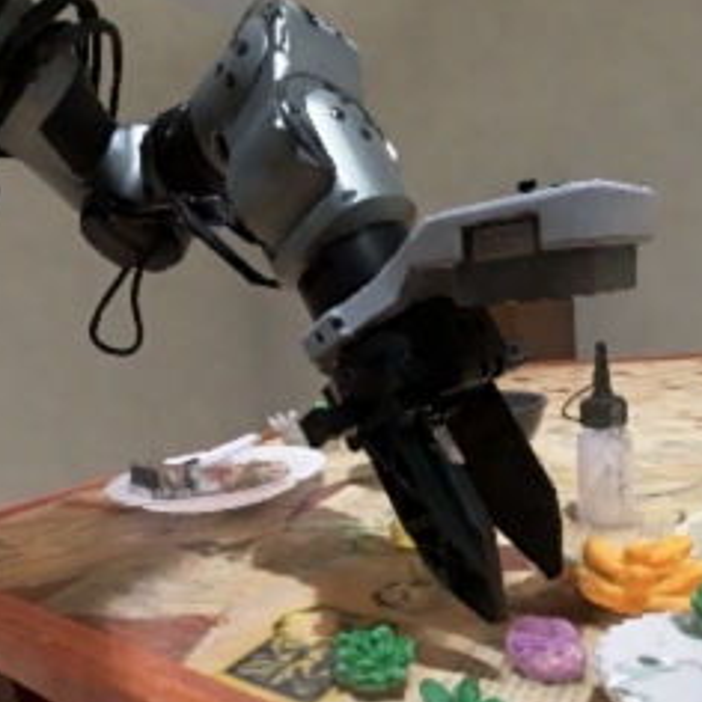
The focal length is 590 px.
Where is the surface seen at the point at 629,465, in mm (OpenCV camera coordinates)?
(146, 65, 318)

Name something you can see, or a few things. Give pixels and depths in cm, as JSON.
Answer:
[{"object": "white squeeze bottle", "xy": [596, 483], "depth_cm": 31.9}, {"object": "purple flower", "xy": [539, 658], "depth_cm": 18.4}]

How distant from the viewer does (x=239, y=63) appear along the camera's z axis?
25.5 cm

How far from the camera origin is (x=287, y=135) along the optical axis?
0.221 metres

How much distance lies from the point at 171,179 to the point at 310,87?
108 millimetres

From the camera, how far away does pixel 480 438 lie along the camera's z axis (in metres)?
0.236

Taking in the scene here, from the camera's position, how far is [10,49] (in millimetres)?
276

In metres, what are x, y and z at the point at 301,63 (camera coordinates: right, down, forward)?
(-0.020, -0.106, 0.246)

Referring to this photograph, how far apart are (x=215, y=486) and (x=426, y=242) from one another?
331mm

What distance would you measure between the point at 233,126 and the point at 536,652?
0.766 ft

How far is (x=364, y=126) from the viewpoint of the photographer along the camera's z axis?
23.5cm

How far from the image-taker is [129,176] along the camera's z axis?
342mm

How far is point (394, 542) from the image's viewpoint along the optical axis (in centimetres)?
31.5

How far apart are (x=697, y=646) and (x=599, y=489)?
156mm

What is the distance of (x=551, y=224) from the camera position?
16.2 cm
